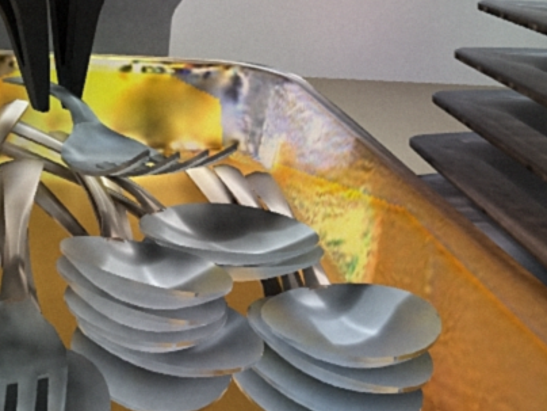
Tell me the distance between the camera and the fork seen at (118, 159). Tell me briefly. Somewhere near 6.2 in.
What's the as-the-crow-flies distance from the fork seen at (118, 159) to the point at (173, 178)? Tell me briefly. Around 5.3 in.
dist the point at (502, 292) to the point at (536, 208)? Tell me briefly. Straight line: 1.5 in.
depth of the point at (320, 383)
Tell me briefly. It's roughly 6.8 in from the lens.
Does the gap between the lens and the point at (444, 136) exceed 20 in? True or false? false
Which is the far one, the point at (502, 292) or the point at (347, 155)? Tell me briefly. I'd go with the point at (347, 155).
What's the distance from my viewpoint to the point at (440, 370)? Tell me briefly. 7.2 in from the camera.
